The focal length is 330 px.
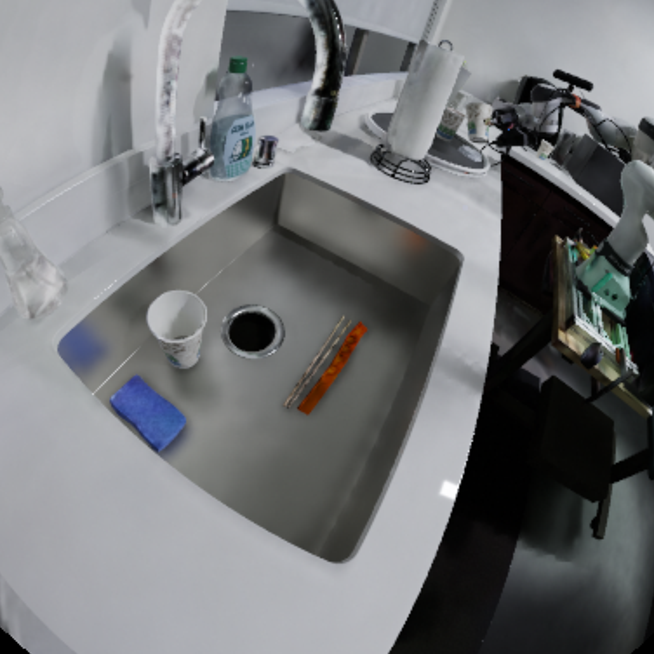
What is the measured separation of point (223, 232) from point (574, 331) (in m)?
0.822

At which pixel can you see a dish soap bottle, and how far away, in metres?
(237,146), 0.493 metres

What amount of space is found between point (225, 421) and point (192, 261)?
272 mm

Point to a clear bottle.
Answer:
[18, 258]

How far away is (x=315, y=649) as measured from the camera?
0.635 ft

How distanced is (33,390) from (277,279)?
49.7 cm

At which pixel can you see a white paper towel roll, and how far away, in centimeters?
(404, 133), 63.1 centimeters

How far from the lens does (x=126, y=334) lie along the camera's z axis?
446 mm

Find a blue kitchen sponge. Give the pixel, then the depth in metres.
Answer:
(157, 423), 0.417 metres

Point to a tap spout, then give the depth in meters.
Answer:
(326, 20), 0.185 meters

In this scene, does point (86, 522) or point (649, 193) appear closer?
point (86, 522)

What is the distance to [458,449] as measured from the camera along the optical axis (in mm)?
345

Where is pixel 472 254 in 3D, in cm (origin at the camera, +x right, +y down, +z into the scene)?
(28.6, -13.7, 58.5)

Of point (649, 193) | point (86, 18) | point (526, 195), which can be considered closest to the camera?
point (86, 18)

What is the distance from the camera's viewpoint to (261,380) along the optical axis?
20.84 inches

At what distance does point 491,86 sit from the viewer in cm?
152.6

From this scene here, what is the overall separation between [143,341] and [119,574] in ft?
1.275

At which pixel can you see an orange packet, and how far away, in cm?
(310, 400), 52.2 cm

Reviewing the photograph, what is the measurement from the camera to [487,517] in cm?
109.5

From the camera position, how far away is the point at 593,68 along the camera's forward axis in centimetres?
106.5

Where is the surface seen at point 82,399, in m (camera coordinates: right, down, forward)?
(-0.257, 0.084, 0.273)

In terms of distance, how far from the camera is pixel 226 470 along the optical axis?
427 mm

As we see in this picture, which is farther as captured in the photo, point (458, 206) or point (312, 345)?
point (458, 206)
